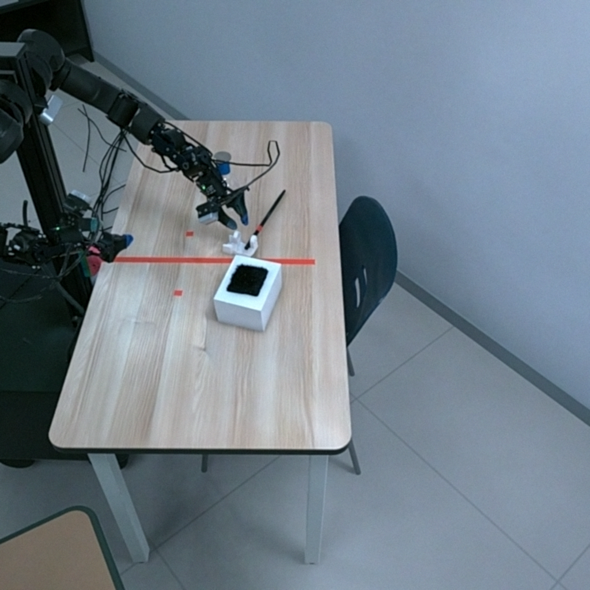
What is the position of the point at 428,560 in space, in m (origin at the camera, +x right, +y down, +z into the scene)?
(0.379, 0.752, 1.846)

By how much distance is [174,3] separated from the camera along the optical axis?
9.618ft

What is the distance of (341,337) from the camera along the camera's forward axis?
1478 mm

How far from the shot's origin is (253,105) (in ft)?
9.270

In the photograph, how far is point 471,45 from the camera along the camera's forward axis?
1824 millimetres

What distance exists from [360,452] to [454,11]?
133.8 cm

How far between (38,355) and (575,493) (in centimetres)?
161.7

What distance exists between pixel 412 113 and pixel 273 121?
45.2 centimetres

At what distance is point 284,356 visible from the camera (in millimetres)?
1439

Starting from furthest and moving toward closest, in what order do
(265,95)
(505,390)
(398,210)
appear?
(265,95) → (398,210) → (505,390)

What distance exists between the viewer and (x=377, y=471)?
2.038 meters

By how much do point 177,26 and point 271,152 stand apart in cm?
138.0

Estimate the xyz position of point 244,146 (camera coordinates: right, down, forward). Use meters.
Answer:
(-0.155, -0.457, 2.009)

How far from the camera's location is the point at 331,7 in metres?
2.181

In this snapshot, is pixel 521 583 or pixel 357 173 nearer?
pixel 521 583

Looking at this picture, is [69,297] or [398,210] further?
[398,210]

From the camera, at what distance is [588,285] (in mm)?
1902
